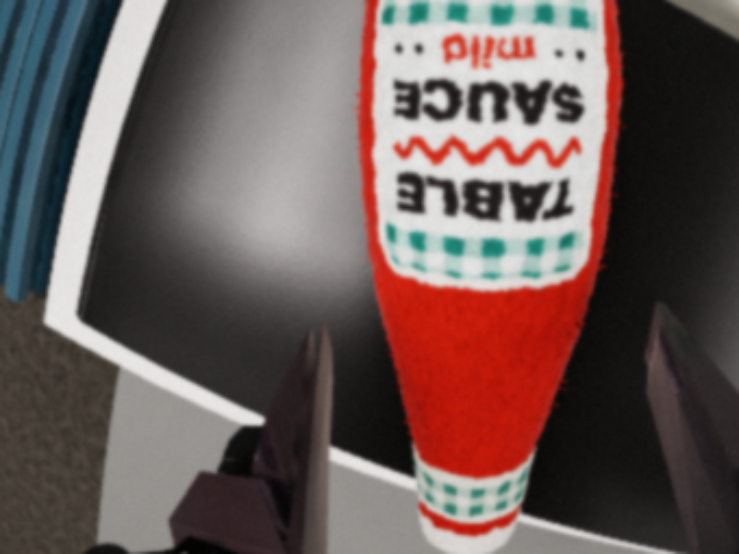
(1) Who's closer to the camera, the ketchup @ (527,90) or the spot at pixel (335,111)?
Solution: the ketchup @ (527,90)
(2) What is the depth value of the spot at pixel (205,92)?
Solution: about 21.5 centimeters
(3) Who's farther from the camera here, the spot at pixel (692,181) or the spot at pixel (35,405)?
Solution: the spot at pixel (35,405)
